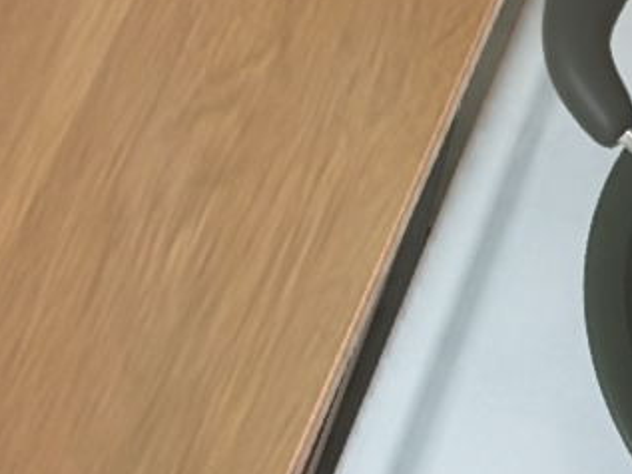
**depth of the point at (200,405)
Tell me briefly.**
The camera is 33.8 cm from the point at (200,405).

**For this image, determine the depth of the point at (439,311). Tell me briefly.**
Close to 36.3 cm.

**From the camera, how far is the point at (238,337)? Tell me briefly.**
34.4 cm or so.

**What's the as-the-crow-flies distance from the point at (200,405) to the point at (238,337)? Tell me briefly.**
My estimate is 2.1 cm.

**How far does the point at (268,469) lie from the point of view of this shot? Tell me briefly.**
Looks like 33.2 cm.

**depth from camera for the point at (517,249)
Tell me briefly.**
Its depth is about 38.0 cm.

